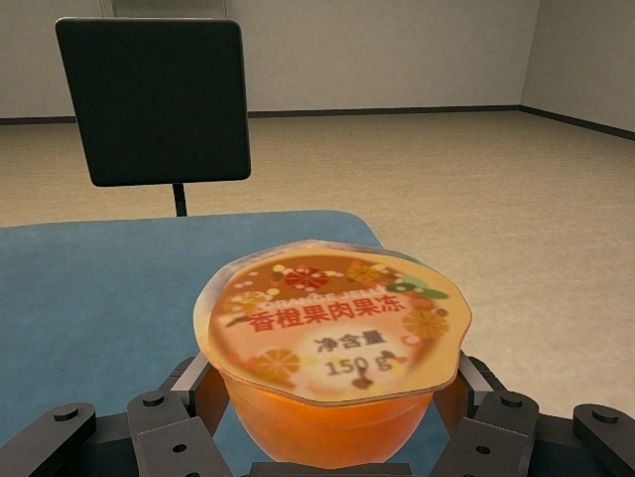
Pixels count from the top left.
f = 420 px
Tell me how far into the scene the orange jelly cup located at <347, 350> sits, measured from the camera. [inches] A rough figure will do. Reply in plain English. From where the picture was taken, the orange jelly cup located at <347, 350> is about 5 in away.
What depth does the camera see the spot at <200, 148> at? [inches] A rough figure will do. Reply in plain English. The z-distance from the camera to the spot at <200, 148> is 45 in.
Depth to the spot at <97, 66>, please. [inches] A rough figure will do. Reply in plain English. The distance from the camera to the spot at <97, 66> comes out to 40 in.
Now find how far the orange jelly cup located at <347, 350> is from the spot at <428, 423>. [inches] A rough figure will do. Reply in plain English. Taking depth into account, the spot at <428, 423> and the orange jelly cup located at <347, 350> are 5 in apart.
When you look at this picture and think about how far things are from the camera, which would you say is nearer, the spot at <178, 274> or the spot at <428, 423>? Reply in plain English. Of the spot at <178, 274> and the spot at <428, 423>, the one in front from the camera's view is the spot at <428, 423>.
